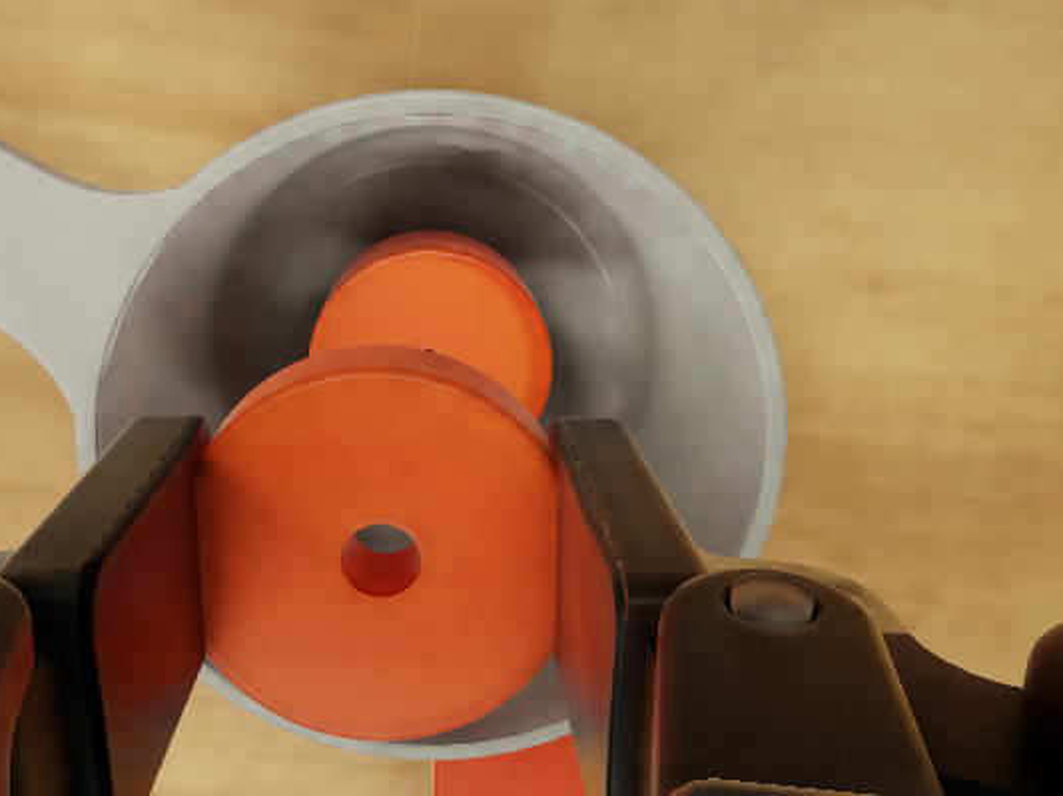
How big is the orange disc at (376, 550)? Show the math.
Actual size ≈ 3.8 cm
Opposite edges: (376, 345), (376, 742)
Apparent size = 742 - 345 = 397 px
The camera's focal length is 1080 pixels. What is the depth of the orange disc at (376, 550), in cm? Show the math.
Depth = focal length × actual size / apparent size = 1080 × 3.8 / 397 = 10.3 cm
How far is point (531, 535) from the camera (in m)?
0.097
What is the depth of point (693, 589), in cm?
6.2
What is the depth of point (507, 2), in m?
0.171
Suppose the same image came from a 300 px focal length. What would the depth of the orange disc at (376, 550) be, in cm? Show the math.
Depth = focal length × actual size / apparent size = 300 × 3.8 / 397 = 2.9 cm
